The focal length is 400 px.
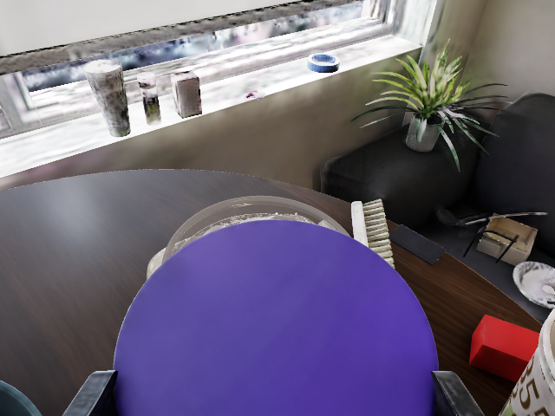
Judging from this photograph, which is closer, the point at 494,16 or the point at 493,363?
the point at 493,363

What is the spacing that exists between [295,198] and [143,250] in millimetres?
167

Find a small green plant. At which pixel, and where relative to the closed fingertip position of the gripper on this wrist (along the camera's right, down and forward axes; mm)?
[420,139], offset (410, -247, 1025)

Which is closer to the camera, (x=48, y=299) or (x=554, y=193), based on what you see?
(x=48, y=299)

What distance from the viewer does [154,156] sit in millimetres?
953

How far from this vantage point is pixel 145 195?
17.36 inches

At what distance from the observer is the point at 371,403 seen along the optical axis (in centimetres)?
10.1

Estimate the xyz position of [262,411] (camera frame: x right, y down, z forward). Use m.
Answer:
(-0.004, 0.051, 0.100)

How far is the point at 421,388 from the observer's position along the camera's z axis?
4.09 inches

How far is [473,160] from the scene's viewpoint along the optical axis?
137.0cm

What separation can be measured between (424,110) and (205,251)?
1.276 meters

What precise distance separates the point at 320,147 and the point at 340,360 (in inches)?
49.26

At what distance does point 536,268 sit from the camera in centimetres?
117.1

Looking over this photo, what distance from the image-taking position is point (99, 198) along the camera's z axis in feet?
1.431

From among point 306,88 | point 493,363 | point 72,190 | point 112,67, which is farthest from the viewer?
point 306,88

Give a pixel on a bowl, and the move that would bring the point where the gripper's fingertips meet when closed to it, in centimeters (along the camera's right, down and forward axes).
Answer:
[525,272], offset (72.8, 14.0, 104.8)

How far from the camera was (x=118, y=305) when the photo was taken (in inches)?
13.09

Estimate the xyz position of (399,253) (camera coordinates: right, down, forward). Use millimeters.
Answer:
(116, 44, 382)

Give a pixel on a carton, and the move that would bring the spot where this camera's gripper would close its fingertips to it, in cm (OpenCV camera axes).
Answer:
[191,103], offset (-20.1, -29.4, 81.5)

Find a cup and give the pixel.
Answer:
[111, 89]

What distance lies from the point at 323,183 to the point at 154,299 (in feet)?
4.002
